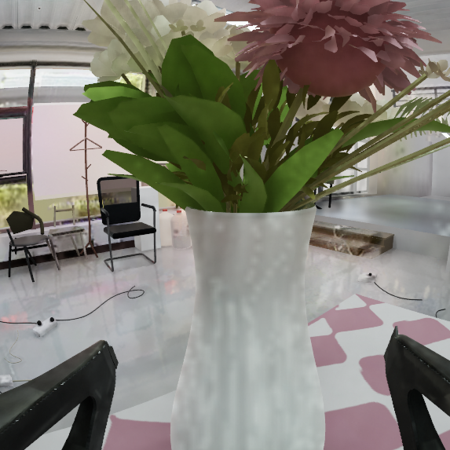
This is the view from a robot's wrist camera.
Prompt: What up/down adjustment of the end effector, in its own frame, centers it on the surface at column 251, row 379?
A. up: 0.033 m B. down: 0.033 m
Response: B

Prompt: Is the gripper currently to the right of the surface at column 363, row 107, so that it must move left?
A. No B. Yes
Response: A

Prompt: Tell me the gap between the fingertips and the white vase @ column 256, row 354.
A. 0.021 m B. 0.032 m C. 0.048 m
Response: B

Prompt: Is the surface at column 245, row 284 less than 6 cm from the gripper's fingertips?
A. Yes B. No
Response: A

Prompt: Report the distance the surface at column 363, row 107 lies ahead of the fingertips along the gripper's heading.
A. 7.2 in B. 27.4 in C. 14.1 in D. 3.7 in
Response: D

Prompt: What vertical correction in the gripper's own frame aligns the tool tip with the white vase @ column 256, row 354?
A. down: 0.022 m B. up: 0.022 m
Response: A

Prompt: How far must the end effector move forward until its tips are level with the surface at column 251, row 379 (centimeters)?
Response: 1.7 cm.

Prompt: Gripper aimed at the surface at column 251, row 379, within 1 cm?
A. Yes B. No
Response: B

